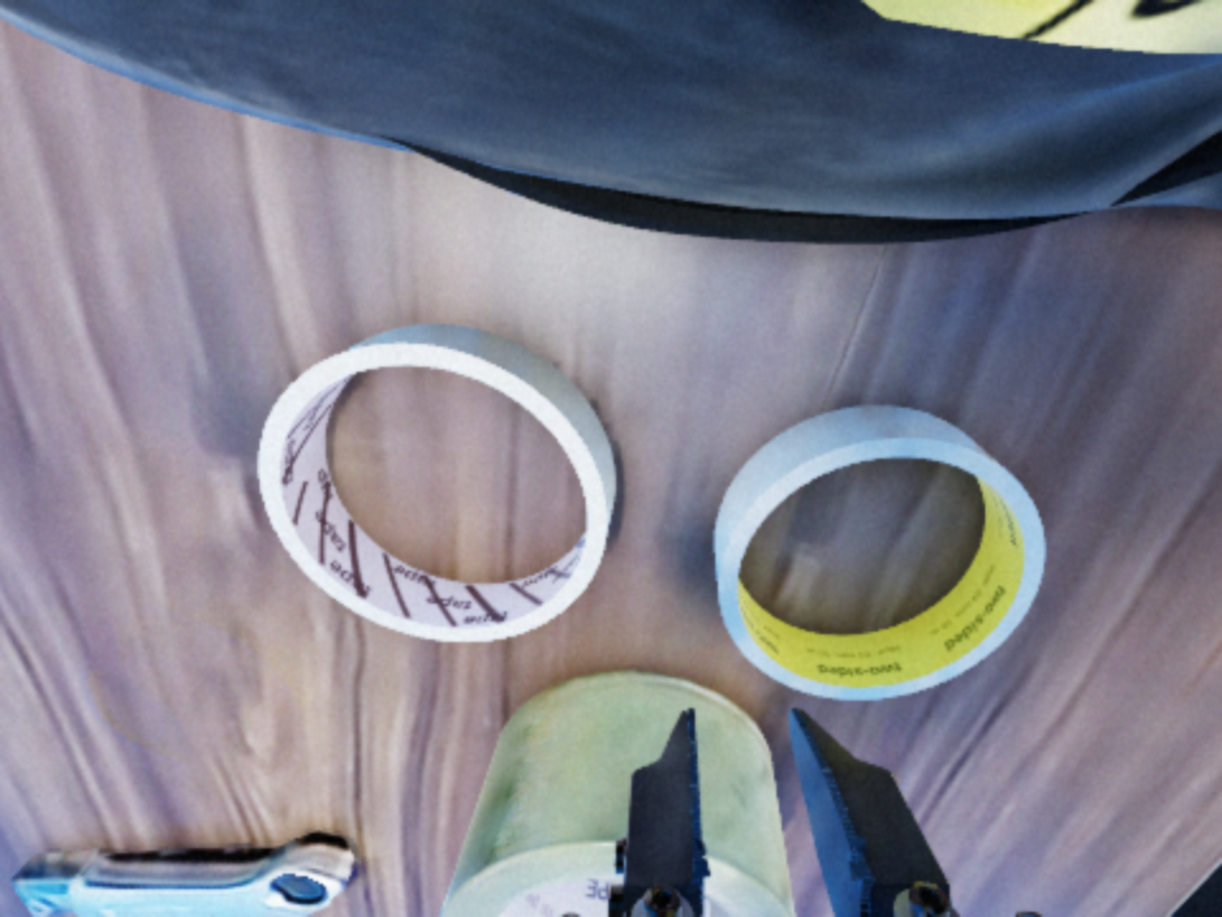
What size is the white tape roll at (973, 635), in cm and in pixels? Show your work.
Real size ~ 9.4 cm
Opposite edges: (715, 552), (1043, 552)
Apparent size = 1043 - 715 = 328 px
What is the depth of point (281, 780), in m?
0.247
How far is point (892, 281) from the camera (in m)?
0.156
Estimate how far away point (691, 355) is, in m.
0.165
